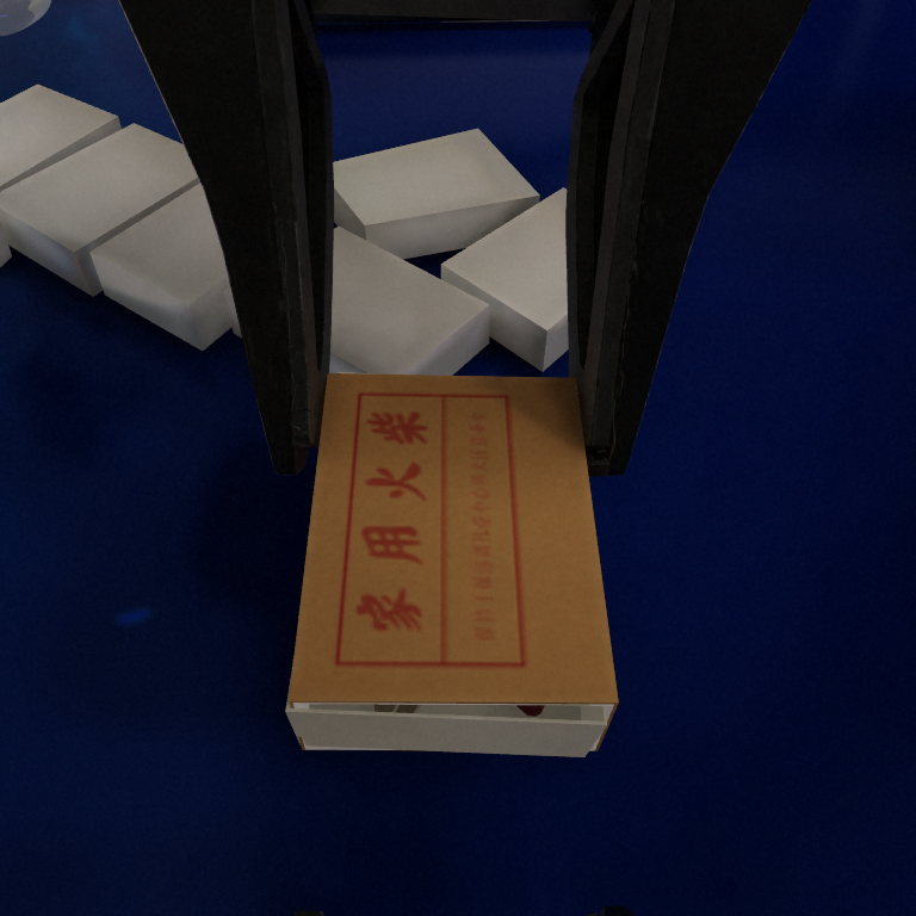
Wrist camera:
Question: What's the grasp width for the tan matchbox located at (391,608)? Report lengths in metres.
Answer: 0.036

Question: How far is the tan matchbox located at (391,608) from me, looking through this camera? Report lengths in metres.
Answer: 0.101

